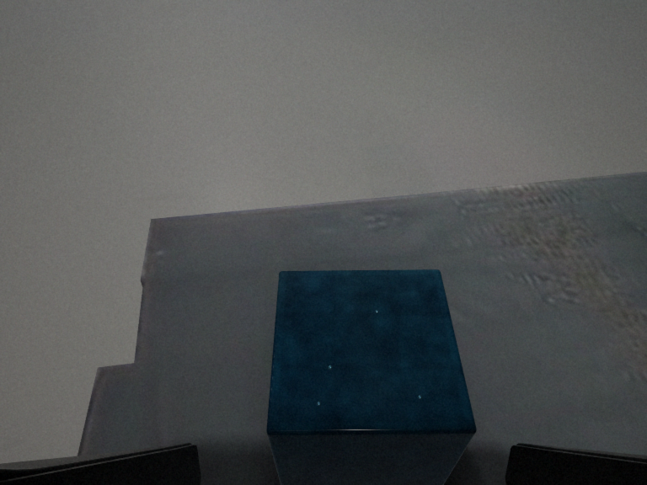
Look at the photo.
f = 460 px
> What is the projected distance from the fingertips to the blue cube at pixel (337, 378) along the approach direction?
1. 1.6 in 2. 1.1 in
2.
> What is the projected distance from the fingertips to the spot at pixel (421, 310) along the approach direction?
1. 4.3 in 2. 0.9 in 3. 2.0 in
3.
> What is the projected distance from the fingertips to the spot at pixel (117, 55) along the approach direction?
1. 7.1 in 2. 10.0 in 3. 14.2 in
3.
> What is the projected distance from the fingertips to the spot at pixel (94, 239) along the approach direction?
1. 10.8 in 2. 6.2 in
2.
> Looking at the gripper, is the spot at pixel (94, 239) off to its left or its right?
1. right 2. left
2.
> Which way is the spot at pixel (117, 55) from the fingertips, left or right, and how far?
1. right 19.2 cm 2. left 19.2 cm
2.
